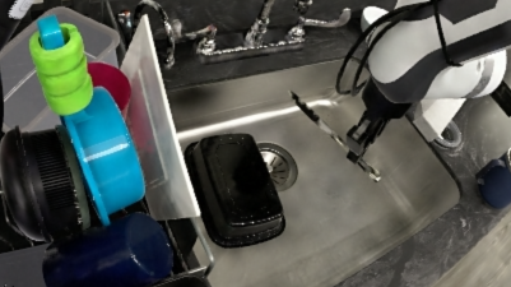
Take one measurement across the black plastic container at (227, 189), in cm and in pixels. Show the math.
Real span ≈ 20.8 cm
Opposite edges: (216, 135), (252, 244)
Apparent span = √((252 − 216)² + (244 − 135)²) = 115 px
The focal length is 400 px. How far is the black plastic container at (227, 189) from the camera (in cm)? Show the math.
Depth = focal length × real span / apparent span = 400 × 20.8 / 115 = 72.3 cm
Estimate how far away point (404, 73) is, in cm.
38.0
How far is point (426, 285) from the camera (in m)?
0.547
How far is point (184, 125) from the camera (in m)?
0.764
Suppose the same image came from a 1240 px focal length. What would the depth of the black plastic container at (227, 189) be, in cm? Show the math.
Depth = focal length × real span / apparent span = 1240 × 20.8 / 115 = 224.3 cm
